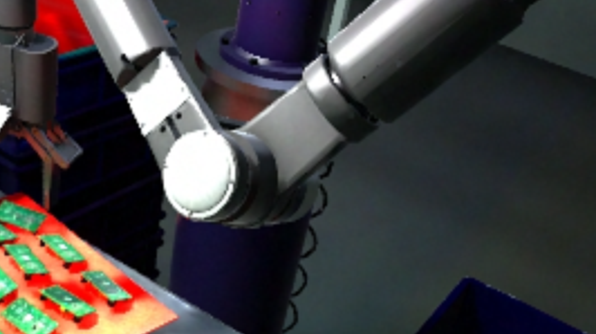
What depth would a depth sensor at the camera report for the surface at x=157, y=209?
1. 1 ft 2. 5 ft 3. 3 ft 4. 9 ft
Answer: 2. 5 ft
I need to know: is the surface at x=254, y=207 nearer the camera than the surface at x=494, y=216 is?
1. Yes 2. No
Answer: 1. Yes
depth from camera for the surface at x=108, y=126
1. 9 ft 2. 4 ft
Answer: 2. 4 ft
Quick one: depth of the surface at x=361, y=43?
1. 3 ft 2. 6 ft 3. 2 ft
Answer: 3. 2 ft
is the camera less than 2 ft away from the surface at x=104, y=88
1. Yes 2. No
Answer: 2. No
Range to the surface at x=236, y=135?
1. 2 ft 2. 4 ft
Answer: 1. 2 ft
